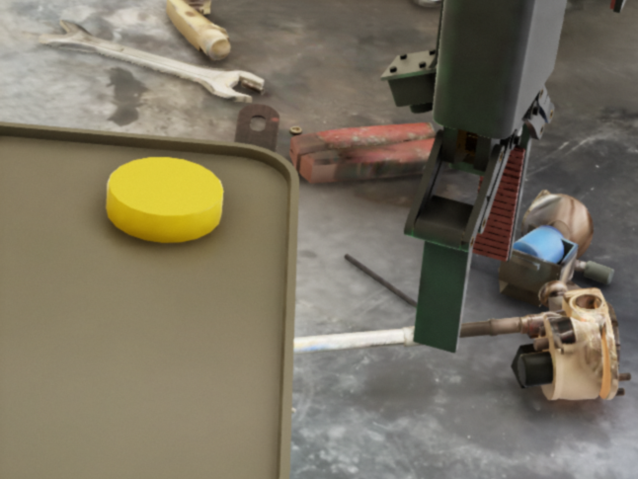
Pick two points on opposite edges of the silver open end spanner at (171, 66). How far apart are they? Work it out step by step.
True size ≈ 14.4 cm
Opposite edges: (56, 34), (234, 84)
Apparent size = √((234 - 56)² + (84 - 34)²) = 185 px
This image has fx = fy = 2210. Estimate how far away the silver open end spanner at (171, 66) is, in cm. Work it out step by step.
Depth = focal length · true size / apparent size = 2210 · 14.4 / 185 = 172.0 cm
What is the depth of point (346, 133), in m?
1.546
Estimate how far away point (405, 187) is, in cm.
153.1
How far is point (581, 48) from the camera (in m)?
1.734
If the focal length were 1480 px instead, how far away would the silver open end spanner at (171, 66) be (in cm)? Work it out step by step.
Depth = focal length · true size / apparent size = 1480 · 14.4 / 185 = 115.2 cm
